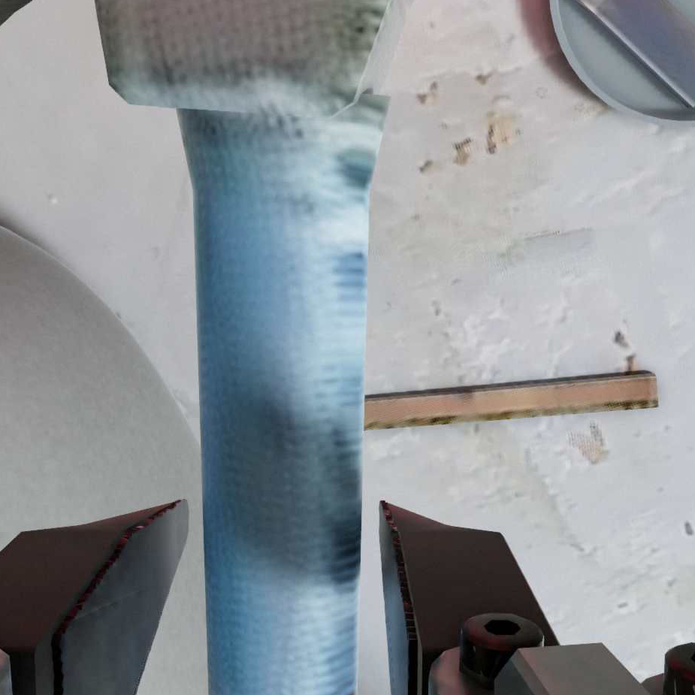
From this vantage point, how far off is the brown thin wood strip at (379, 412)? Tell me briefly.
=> Roughly 62.7 cm from the viewpoint.
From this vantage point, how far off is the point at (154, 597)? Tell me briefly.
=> Roughly 10.4 cm from the viewpoint.
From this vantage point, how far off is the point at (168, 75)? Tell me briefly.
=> Roughly 9.1 cm from the viewpoint.
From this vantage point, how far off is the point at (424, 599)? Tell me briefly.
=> Roughly 7.5 cm from the viewpoint.
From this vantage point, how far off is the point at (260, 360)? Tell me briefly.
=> Roughly 10.1 cm from the viewpoint.
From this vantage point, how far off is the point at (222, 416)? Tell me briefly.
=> Roughly 10.5 cm from the viewpoint.
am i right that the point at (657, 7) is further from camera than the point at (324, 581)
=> Yes
